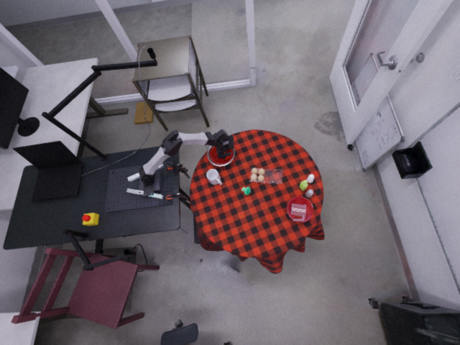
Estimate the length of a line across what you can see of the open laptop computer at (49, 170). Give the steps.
Physical size ≈ 38.4 cm
Edges: (45, 143), (54, 199)
Size in the image = √((54 - 45)² + (199 - 143)²) = 57 px
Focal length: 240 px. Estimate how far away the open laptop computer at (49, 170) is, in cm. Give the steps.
Depth = focal length × physical size / size in the image = 240 × 38.4 / 57 = 161.7 cm
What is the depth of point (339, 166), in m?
2.39
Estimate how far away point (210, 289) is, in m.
2.10
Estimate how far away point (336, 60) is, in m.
2.55
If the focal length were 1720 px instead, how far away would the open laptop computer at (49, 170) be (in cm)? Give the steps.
Depth = focal length × physical size / size in the image = 1720 × 38.4 / 57 = 1158.7 cm
